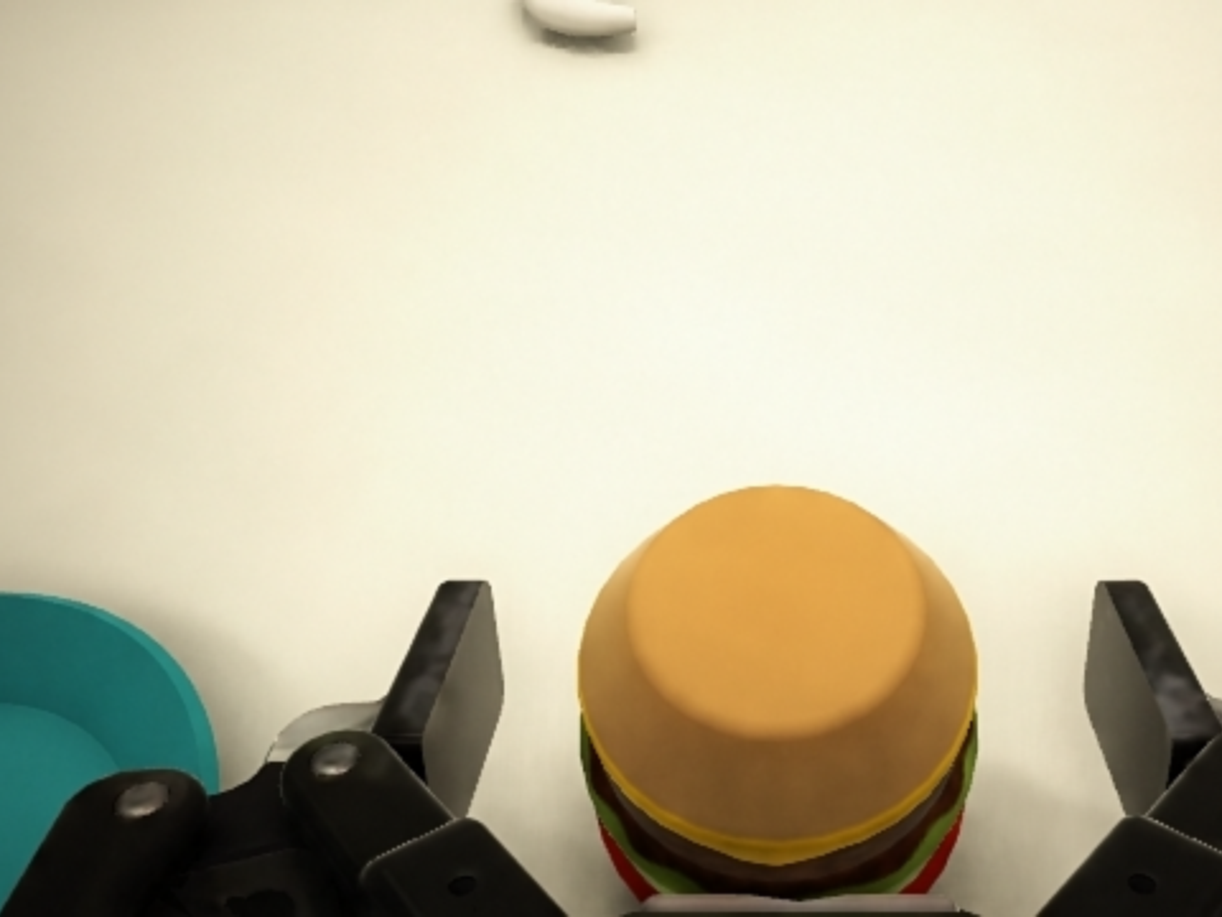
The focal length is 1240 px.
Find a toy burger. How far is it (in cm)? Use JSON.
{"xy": [785, 683], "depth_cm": 13.6}
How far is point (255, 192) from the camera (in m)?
0.29
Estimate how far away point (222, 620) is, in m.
0.21
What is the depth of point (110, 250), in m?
0.28
